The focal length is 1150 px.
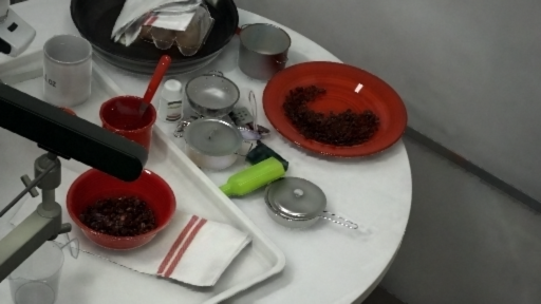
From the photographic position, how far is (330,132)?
2007 millimetres

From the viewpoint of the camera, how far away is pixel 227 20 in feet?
7.152

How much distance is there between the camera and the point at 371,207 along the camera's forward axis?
189.8 cm

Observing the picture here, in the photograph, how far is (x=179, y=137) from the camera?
6.433 ft

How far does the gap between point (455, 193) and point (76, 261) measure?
0.910 m

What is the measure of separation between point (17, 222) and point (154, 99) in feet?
1.258

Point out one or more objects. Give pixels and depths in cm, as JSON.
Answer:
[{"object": "red plate", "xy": [339, 84], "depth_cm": 211.8}, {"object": "steel pot", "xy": [267, 40], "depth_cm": 214.5}, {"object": "mug", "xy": [63, 49], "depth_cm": 198.0}, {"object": "red bowl", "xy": [163, 208], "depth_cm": 177.6}]

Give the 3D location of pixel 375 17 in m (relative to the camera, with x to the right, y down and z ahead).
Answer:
(0.204, -0.261, 2.232)

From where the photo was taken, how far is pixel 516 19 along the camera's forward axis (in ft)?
6.672

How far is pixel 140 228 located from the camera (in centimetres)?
176.8

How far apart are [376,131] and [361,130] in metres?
0.031

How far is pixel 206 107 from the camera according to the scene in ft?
6.617

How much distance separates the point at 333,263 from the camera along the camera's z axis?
5.884ft

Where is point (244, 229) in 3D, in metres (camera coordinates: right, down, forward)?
(-0.040, 0.121, 1.791)

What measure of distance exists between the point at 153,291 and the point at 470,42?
0.800 m

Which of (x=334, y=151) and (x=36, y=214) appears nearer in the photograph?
(x=36, y=214)

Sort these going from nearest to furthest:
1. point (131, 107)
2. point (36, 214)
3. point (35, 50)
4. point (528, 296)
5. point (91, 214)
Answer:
point (36, 214) → point (91, 214) → point (131, 107) → point (35, 50) → point (528, 296)

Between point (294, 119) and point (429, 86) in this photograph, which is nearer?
point (294, 119)
